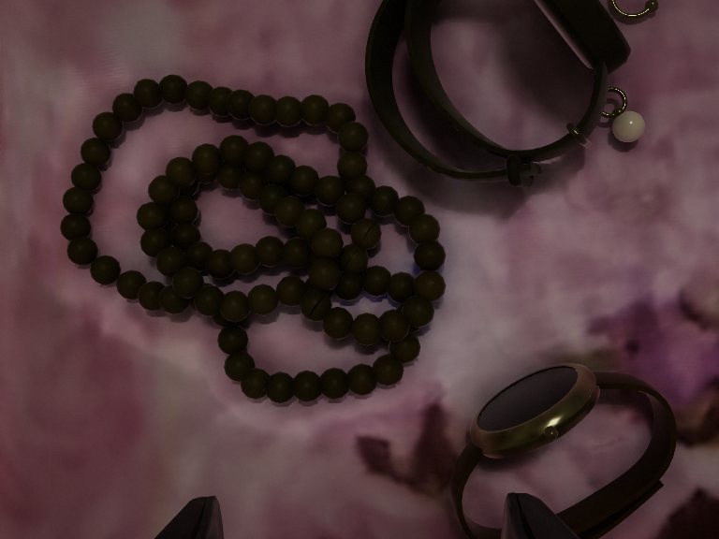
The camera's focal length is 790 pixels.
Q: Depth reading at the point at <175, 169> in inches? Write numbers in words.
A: Nine inches
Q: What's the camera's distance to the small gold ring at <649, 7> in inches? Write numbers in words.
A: Eight inches
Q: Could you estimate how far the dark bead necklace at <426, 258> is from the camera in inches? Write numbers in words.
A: Eight inches
